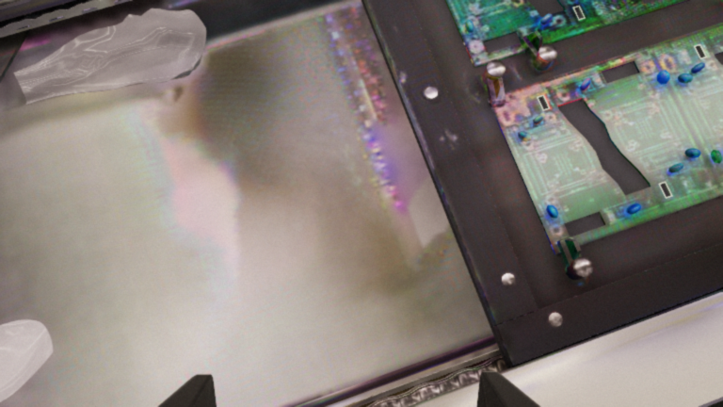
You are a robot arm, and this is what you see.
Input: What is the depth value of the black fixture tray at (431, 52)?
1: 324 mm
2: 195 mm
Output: 1
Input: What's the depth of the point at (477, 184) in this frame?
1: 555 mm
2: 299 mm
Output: 2
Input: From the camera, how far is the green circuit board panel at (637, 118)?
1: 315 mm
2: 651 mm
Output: 1
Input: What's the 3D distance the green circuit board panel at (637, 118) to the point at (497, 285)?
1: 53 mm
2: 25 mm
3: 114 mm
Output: 3
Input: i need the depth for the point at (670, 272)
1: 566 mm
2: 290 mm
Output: 2
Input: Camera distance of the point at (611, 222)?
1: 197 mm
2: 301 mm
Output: 2
